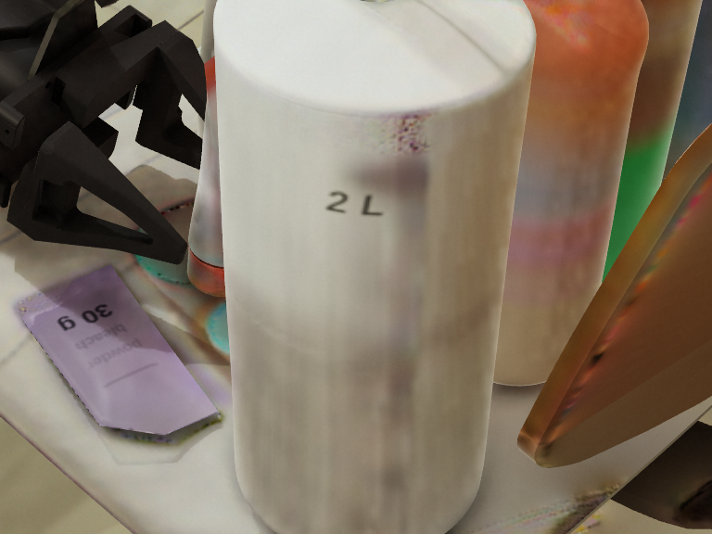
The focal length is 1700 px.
Figure out the depth difference between the surface at (x=138, y=120) and the closer surface at (x=95, y=21)
Tell me briefly.
By about 12.0 cm.
Could you estimate how far the surface at (x=377, y=213) is from the camera? Tell me briefly.
It's about 60.1 cm away.
In this picture, how far from the camera is the purple sachet near (x=146, y=388)? Tell me briefly.
The depth is 77.0 cm.
I need to know which of the surface at (x=24, y=316) and the surface at (x=395, y=382) is farther from the camera. Tell me briefly.
My answer is the surface at (x=24, y=316).
The surface at (x=617, y=462) is how far from the camera? Tell me briefly.
The depth is 76.5 cm.
